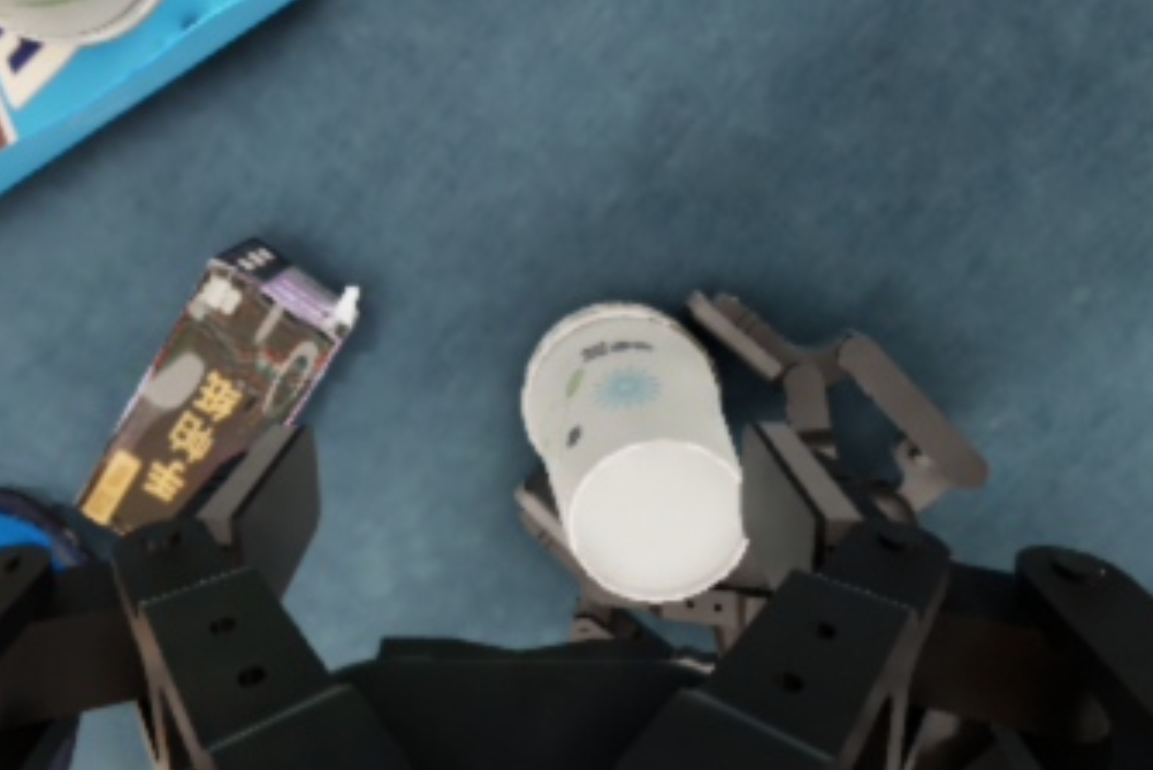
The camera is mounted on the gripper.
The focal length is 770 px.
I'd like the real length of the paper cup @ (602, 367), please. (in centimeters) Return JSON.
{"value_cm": 9.7}
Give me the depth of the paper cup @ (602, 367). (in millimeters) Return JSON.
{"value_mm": 239}
